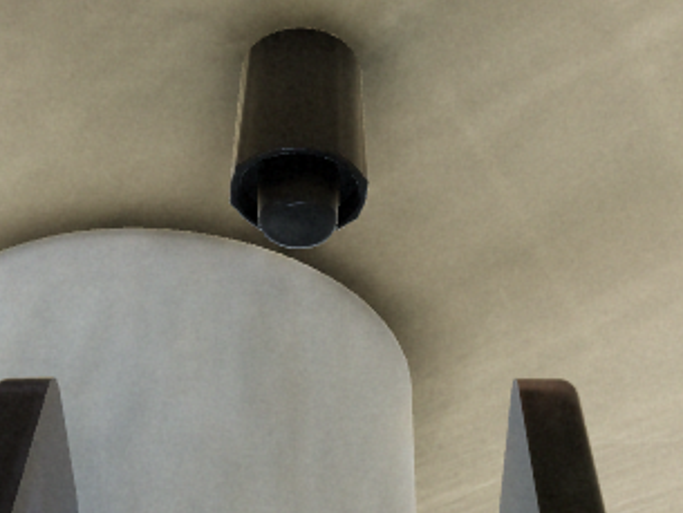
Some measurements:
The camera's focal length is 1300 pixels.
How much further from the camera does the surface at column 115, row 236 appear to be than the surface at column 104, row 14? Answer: Roughly 0.029 metres farther from the camera.
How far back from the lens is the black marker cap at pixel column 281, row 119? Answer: Approximately 0.162 metres.
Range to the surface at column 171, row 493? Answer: Close to 0.174 metres.
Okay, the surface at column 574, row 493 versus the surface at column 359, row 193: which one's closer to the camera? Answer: Pretty sure it's the surface at column 574, row 493.
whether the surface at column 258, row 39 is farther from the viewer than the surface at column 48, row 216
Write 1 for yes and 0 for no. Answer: 0
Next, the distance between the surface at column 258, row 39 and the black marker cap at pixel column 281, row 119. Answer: Straight line: 0.018 metres.
